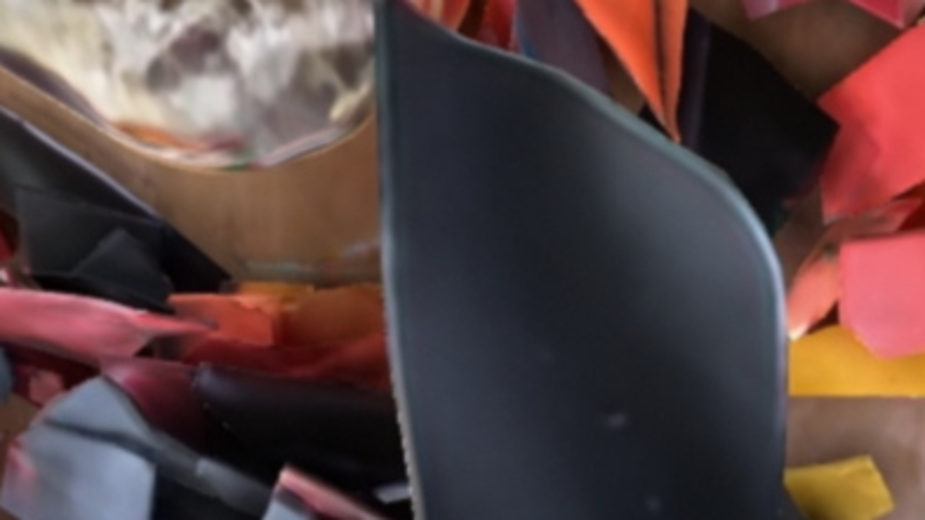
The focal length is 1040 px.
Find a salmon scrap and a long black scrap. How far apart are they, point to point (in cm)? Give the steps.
Salmon scrap: at (895, 92), depth ≈ 22.9 cm
Long black scrap: at (542, 422), depth ≈ 9.2 cm
Gap in the image plane ≈ 9.0 cm
Depth gap = 22.9 − 9.2 = 13.7 cm
Distance = √(gap in the image plane² + depth gap²) = √(9.0² + 13.7²) = 16.4 cm
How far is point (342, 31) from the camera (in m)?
0.154
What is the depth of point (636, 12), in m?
0.230
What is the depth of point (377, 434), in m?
0.256
